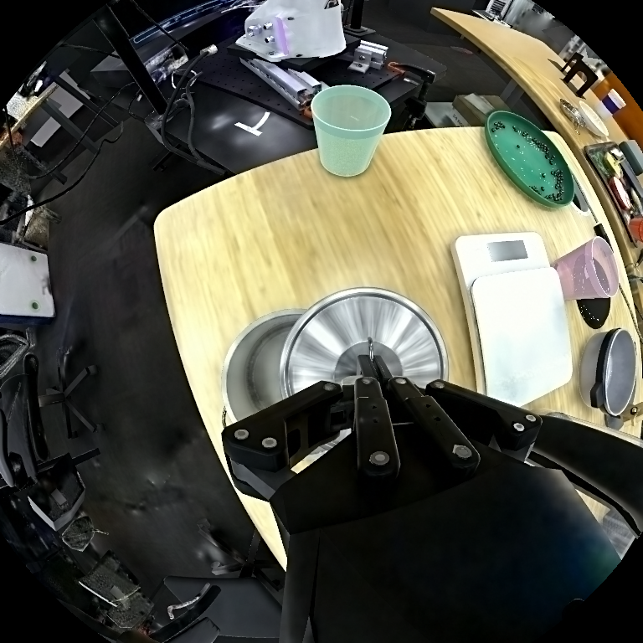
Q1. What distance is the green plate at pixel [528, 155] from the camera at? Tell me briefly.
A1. Along the camera's viewing axis, the green plate at pixel [528, 155] is 27.3 centimeters out.

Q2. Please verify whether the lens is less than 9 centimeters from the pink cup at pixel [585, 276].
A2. no

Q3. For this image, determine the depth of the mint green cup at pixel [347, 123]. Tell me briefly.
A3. The distance between the lens and the mint green cup at pixel [347, 123] is 24.3 centimeters.

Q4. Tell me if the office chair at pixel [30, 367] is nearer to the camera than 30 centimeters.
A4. no

